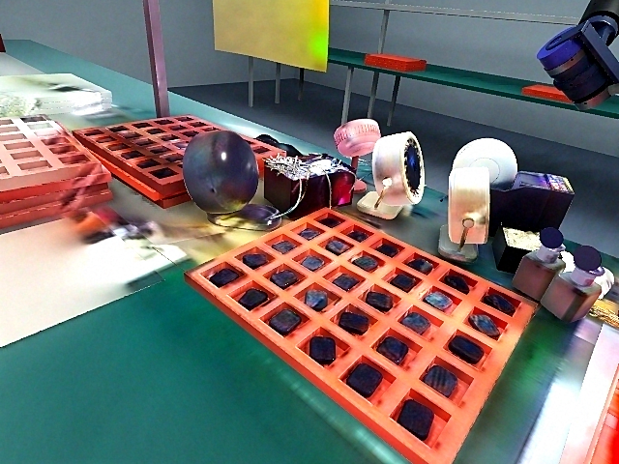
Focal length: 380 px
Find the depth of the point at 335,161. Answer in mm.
approximately 905 mm
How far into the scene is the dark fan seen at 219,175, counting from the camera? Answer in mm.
approximately 683 mm
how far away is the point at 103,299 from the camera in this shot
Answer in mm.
approximately 557 mm
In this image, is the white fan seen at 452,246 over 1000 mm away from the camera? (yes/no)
no
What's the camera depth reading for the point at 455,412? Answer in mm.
approximately 422 mm
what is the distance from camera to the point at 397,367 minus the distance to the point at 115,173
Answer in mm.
approximately -422 mm
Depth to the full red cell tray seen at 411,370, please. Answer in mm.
approximately 467 mm
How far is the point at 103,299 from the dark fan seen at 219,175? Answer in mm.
approximately 276 mm
